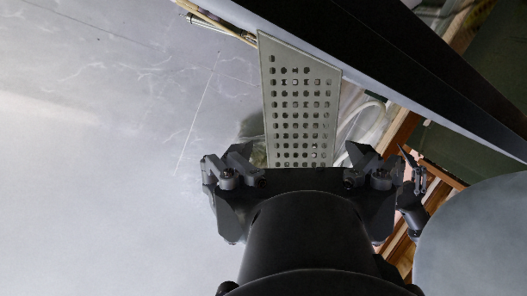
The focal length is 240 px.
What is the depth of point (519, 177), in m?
0.12
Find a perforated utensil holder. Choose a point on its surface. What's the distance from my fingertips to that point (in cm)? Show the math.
Where the fingertips would meet: pixel (299, 141), depth ≈ 23.8 cm
Perforated utensil holder: pixel (283, 52), depth ≈ 20.8 cm
Ahead = object depth - fingertip depth = 20.8 - 23.8 = -3.0 cm
Right of the fingertips ≈ -1.5 cm
Down from the fingertips ≈ -7.8 cm
Total distance = √(ahead² + right² + down²) = √((-3.0)² + (-1.5)² + (-7.8)²) = 8.5 cm
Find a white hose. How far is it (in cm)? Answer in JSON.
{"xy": [378, 102], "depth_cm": 78.4}
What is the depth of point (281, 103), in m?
0.22
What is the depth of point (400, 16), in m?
0.16
